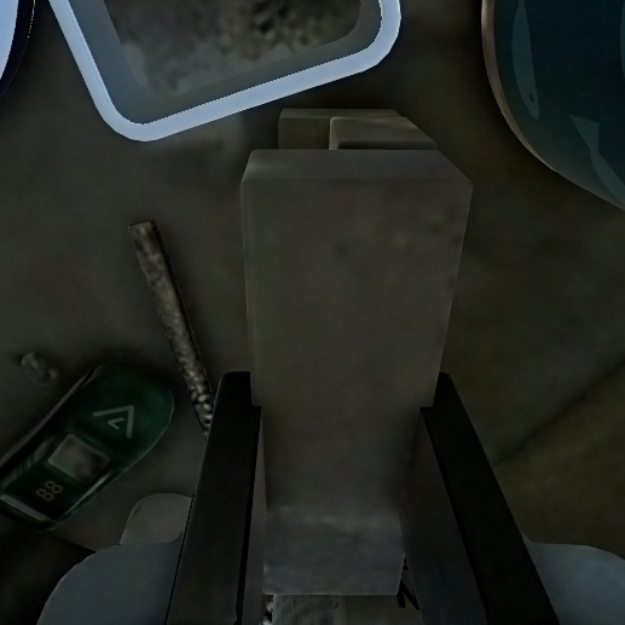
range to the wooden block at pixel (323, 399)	6.6 cm.
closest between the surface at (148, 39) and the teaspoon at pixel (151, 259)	The surface at (148, 39).
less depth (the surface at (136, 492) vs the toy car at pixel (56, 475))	The toy car at pixel (56, 475).
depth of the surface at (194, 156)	11.0 cm.
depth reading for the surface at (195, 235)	11.9 cm.
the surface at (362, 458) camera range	7.1 cm.
